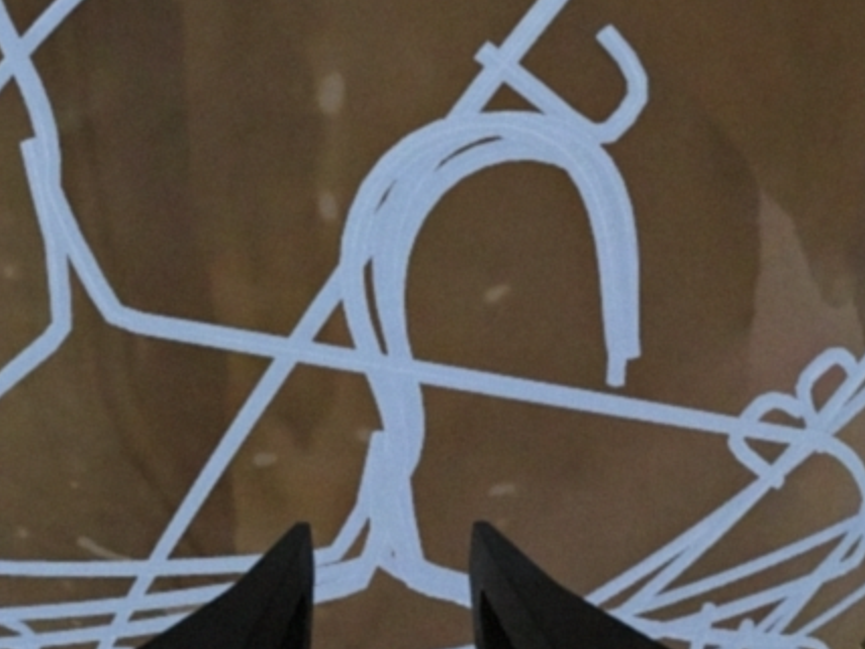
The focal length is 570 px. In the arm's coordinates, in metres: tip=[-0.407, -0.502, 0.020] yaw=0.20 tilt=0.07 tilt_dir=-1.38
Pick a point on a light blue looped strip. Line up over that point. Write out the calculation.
Light blue looped strip: pixel (506, 59)
Going straight down, the gripper lands at: (390, 495)
Gap right in the image ≈ 0.022 m
Gap up in the image ≈ 0.093 m
Image right, in the arm's axes = (cos(yaw), sin(yaw)) = (cos(0.20), sin(0.20)) = (0.980, 0.199)
Image up, in the arm's axes = (-sin(yaw), cos(yaw)) = (-0.199, 0.980)
Move = gap right × image right + gap up × image up = 0.022 × (0.980, 0.199) + 0.093 × (-0.199, 0.980) = (0.003, 0.096) m
Goal = tip + move = (-0.407, -0.502) + (0.003, 0.096) = (-0.404, -0.406) m
Distance to move = √(0.003² + 0.096²) = 0.096 m
Lined up already (within 0.02 m)? 0.096 ≥ 0.02, so no
